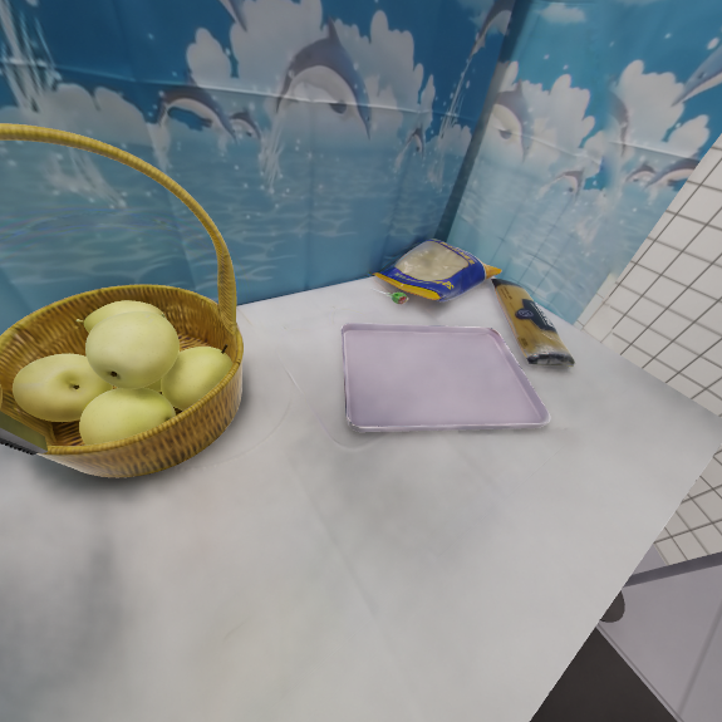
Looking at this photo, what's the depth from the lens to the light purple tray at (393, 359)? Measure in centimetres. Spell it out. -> Forty-nine centimetres.
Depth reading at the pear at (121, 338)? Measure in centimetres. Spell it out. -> Twenty-eight centimetres.
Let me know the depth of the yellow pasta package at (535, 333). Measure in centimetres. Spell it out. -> Fifty-four centimetres.
